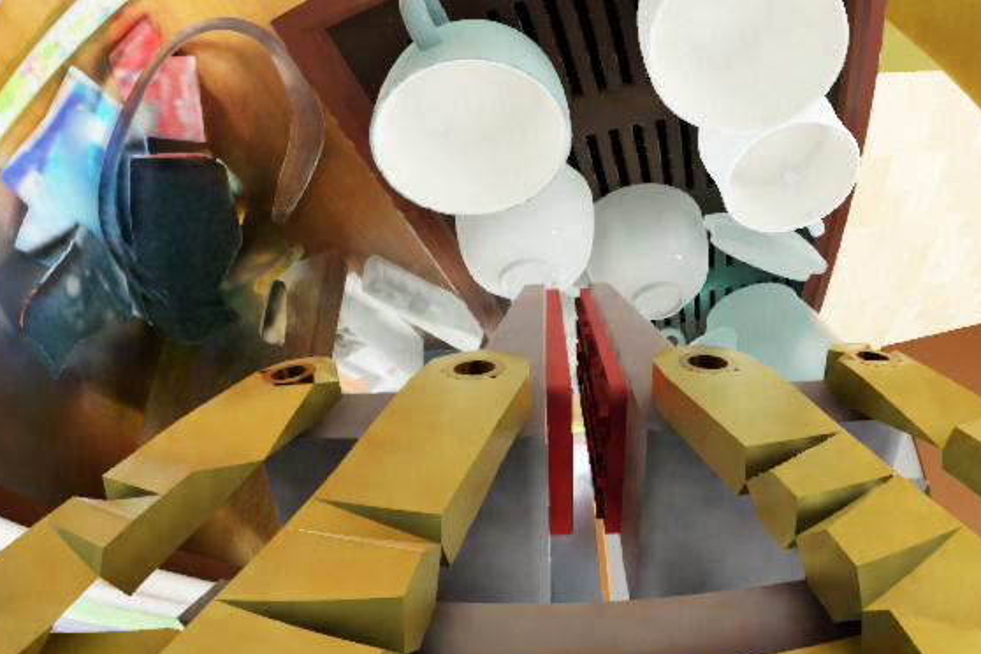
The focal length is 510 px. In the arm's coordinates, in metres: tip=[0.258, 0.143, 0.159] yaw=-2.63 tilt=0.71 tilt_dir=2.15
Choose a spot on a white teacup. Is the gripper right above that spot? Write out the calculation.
White teacup: at (728, 57)
Spot straight below the gripper: (536, 81)
Error right in the image: about 0.071 m
Error up in the image: about 0.013 m
Image right, in the arm's axes = (cos(yaw), sin(yaw)) = (cos(-2.63), sin(-2.63)) = (-0.872, -0.490)
Image up, in the arm's axes = (-sin(yaw), cos(yaw)) = (0.490, -0.872)
Move = error right * image right + error up * image up = 0.071 * (-0.872, -0.490) + 0.013 * (0.490, -0.872) = (-0.056, -0.046) m
Target = tip + move = (0.258, 0.143) + (-0.056, -0.046) = (0.202, 0.097) m
Length of the move = sqrt((-0.056)^2 + (-0.046)^2) = 0.072 m
Lined up (within 0.02 m)? 0.072 >= 0.02, so no
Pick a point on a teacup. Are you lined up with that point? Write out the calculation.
Teacup: at (463, 139)
Spot straight below the gripper: (536, 81)
Error right in the image: about -0.030 m
Error up in the image: about -0.022 m
Image right, in the arm's axes = (cos(yaw), sin(yaw)) = (cos(-2.63), sin(-2.63)) = (-0.872, -0.490)
Image up, in the arm's axes = (-sin(yaw), cos(yaw)) = (0.490, -0.872)
Move = error right * image right + error up * image up = -0.030 * (-0.872, -0.490) + (-0.022) * (0.490, -0.872) = (0.015, 0.034) m
Target = tip + move = (0.258, 0.143) + (0.015, 0.034) = (0.273, 0.177) m
Length of the move = sqrt(0.015^2 + 0.034^2) = 0.037 m
Lined up (within 0.02 m)? 0.037 >= 0.02, so no
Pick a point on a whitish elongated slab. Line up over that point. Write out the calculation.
Whitish elongated slab: at (447, 312)
Spot straight below the gripper: (536, 81)
Error right in the image: about -0.066 m
Error up in the image: about -0.187 m
Image right, in the arm's axes = (cos(yaw), sin(yaw)) = (cos(-2.63), sin(-2.63)) = (-0.872, -0.490)
Image up, in the arm's axes = (-sin(yaw), cos(yaw)) = (0.490, -0.872)
Move = error right * image right + error up * image up = -0.066 * (-0.872, -0.490) + (-0.187) * (0.490, -0.872) = (-0.034, 0.195) m
Target = tip + move = (0.258, 0.143) + (-0.034, 0.195) = (0.224, 0.338) m
Length of the move = sqrt((-0.034)^2 + 0.195^2) = 0.198 m
Lined up before moving (within 0.02 m)? 0.198 >= 0.02, so no
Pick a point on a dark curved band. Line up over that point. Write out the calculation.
Dark curved band: at (297, 166)
Spot straight below the gripper: (536, 81)
Error right in the image: about -0.112 m
Error up in the image: about -0.039 m
Image right, in the arm's axes = (cos(yaw), sin(yaw)) = (cos(-2.63), sin(-2.63)) = (-0.872, -0.490)
Image up, in the arm's axes = (-sin(yaw), cos(yaw)) = (0.490, -0.872)
Move = error right * image right + error up * image up = -0.112 * (-0.872, -0.490) + (-0.039) * (0.490, -0.872) = (0.079, 0.089) m
Target = tip + move = (0.258, 0.143) + (0.079, 0.089) = (0.337, 0.232) m
Length of the move = sqrt(0.079^2 + 0.089^2) = 0.119 m
Lined up before moving (within 0.02 m)? 0.119 >= 0.02, so no
